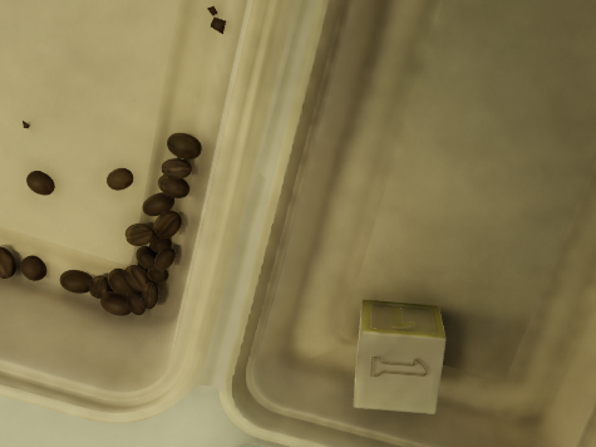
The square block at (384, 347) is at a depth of 9 in.
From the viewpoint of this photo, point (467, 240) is 9 in away.
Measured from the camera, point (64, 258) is 11 in away.
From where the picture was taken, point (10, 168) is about 10 in away.
